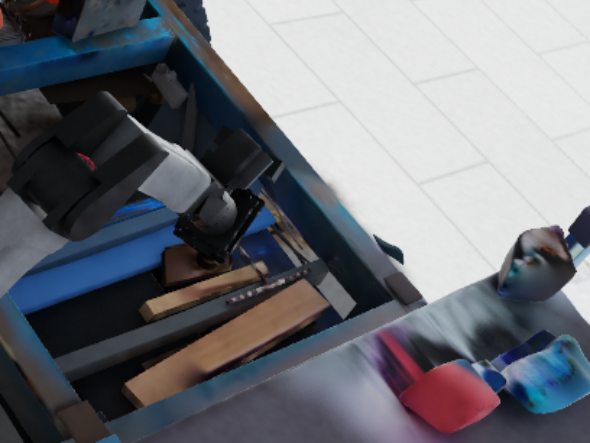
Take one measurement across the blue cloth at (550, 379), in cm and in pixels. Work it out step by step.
Physical size ≈ 7.4 cm
Endpoints: (535, 353), (566, 406)
Apparent size = √((566 − 535)² + (406 − 353)²) = 61 px
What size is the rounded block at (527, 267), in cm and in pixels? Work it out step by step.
Physical size ≈ 9.7 cm
Endpoints: (498, 277), (571, 253)
Apparent size = √((571 − 498)² + (277 − 253)²) = 77 px
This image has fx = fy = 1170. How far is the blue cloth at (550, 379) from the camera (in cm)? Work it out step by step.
Distance from the camera = focal length × physical size / apparent size = 1170 × 7.4 / 61 = 141.9 cm
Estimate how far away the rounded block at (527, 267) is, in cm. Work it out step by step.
Distance from the camera = focal length × physical size / apparent size = 1170 × 9.7 / 77 = 147.4 cm
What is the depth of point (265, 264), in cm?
182.0
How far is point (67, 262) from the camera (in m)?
1.65
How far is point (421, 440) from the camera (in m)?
1.36
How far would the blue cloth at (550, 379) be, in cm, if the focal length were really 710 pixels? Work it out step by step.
Distance from the camera = focal length × physical size / apparent size = 710 × 7.4 / 61 = 86.1 cm
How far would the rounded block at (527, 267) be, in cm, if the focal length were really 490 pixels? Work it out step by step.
Distance from the camera = focal length × physical size / apparent size = 490 × 9.7 / 77 = 61.7 cm
